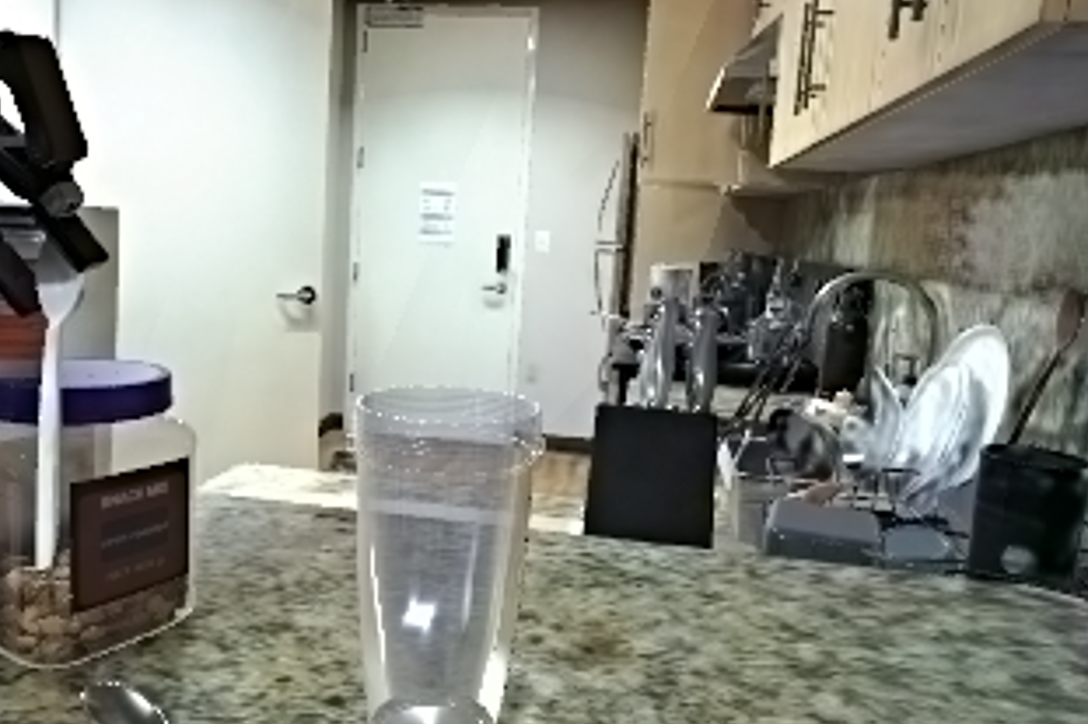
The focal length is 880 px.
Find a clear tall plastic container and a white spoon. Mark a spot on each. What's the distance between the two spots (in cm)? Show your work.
Clear tall plastic container: pixel (449, 561), depth ≈ 43.3 cm
White spoon: pixel (54, 288), depth ≈ 43.6 cm
Offset in the image plane ≈ 23.7 cm
Depth offset = 43.6 - 43.3 = 0.3 cm
Straight-line distance = sqrt(offset in the image plane^2 + depth offset^2) = sqrt(23.7^2 + 0.3^2) = 23.7 cm
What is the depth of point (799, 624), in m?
0.665
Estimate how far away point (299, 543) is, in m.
0.769
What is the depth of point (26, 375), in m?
0.546
